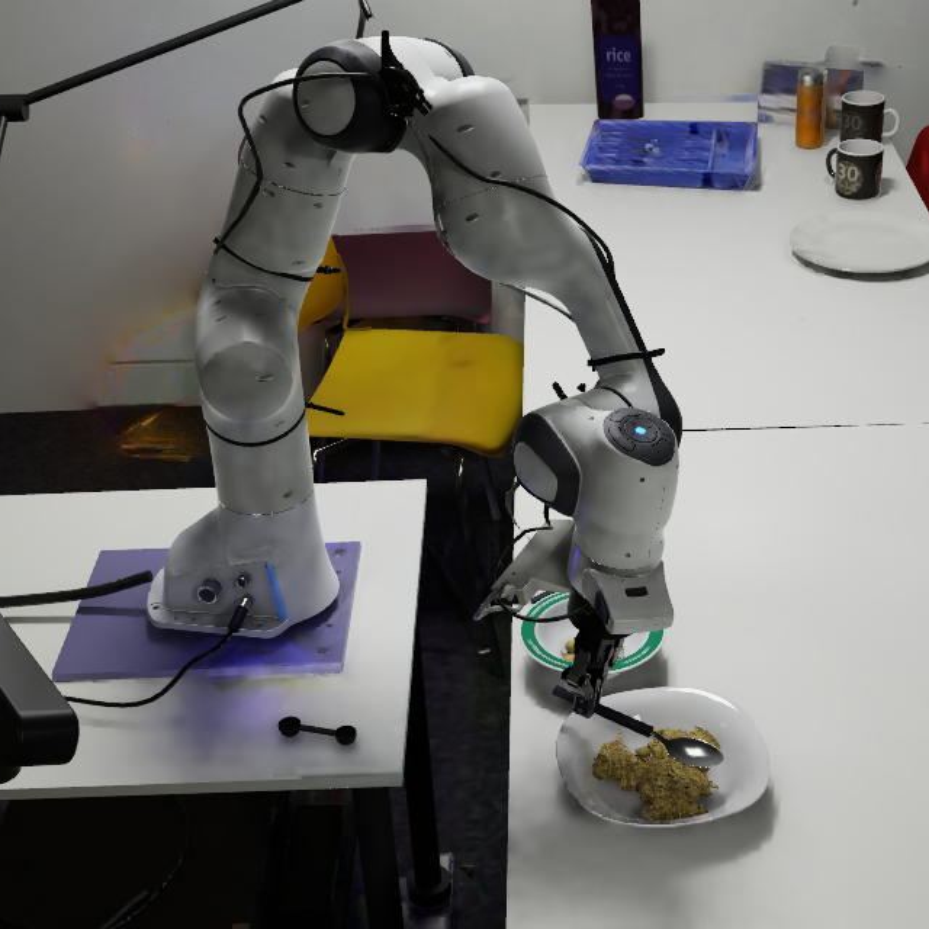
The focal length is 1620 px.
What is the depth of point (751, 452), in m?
2.255
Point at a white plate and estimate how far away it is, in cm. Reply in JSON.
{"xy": [819, 237], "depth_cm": 286.7}
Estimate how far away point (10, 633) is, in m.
0.876
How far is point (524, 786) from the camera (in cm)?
168.9
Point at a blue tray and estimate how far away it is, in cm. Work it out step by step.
Pixel: (696, 151)
Endpoints: (583, 150), (756, 156)
Size in pixels = √((756 − 583)² + (156 − 150)²) = 173 px
True size ≈ 33.9 cm
Depth = focal length × true size / size in pixels = 1620 × 33.9 / 173 = 317.4 cm
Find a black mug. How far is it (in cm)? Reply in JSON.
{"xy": [861, 158], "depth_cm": 298.2}
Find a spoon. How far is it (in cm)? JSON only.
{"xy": [696, 756], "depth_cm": 165.4}
